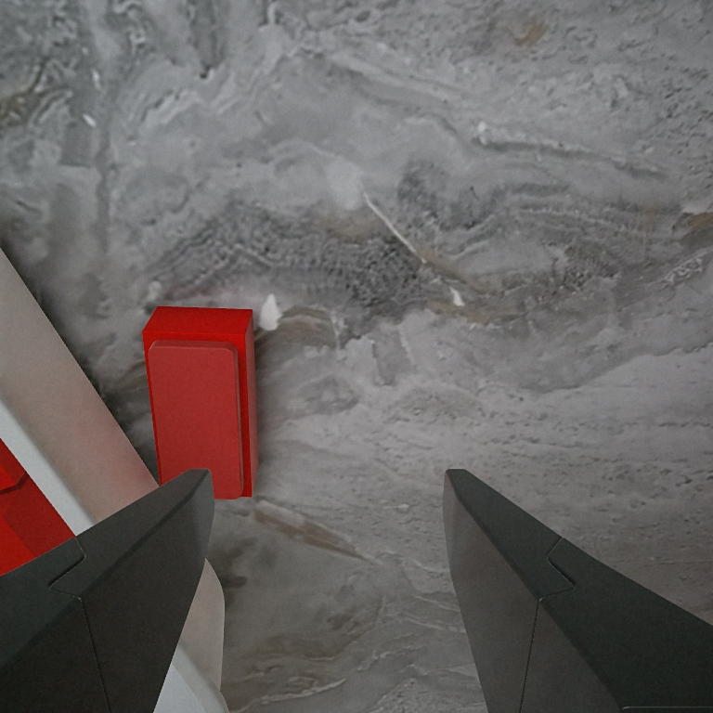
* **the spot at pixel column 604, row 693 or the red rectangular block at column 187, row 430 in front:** The spot at pixel column 604, row 693.
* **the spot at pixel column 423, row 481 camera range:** 27.0 centimetres.
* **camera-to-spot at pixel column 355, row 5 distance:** 19.4 centimetres.
